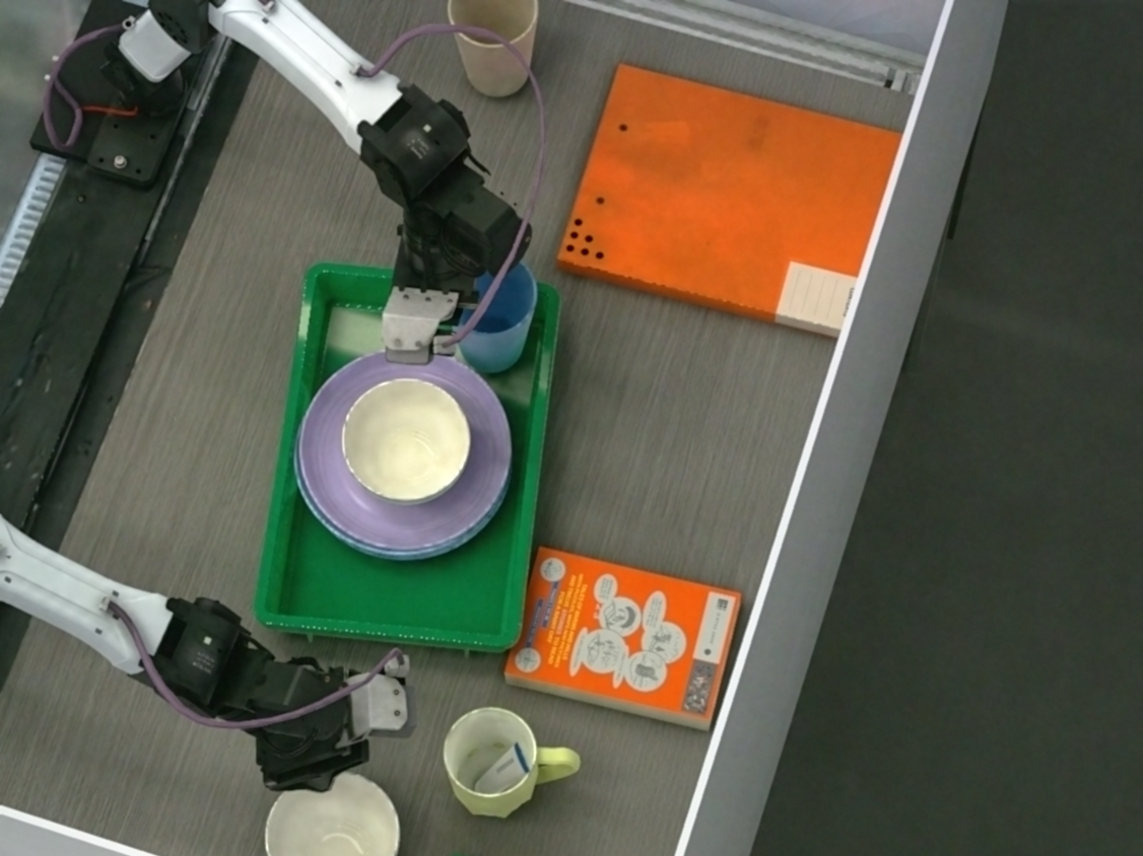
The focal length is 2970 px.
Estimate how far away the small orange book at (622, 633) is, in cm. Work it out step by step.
True span: about 13.4 cm
Edges: (606, 706), (638, 570)
Span in pixels = sqrt((638 - 606)^2 + (706 - 570)^2) = 140 px
Depth = focal length * true span / span in pixels = 2970 * 13.4 / 140 = 284.3 cm
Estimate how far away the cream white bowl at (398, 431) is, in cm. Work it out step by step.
True span: about 12.1 cm
Edges: (361, 485), (450, 396)
Span in pixels = sqrt((450 - 361)^2 + (485 - 396)^2) = 126 px
Depth = focal length * true span / span in pixels = 2970 * 12.1 / 126 = 285.2 cm
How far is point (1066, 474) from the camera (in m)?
3.679
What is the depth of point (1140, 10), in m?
3.919
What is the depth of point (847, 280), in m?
2.912
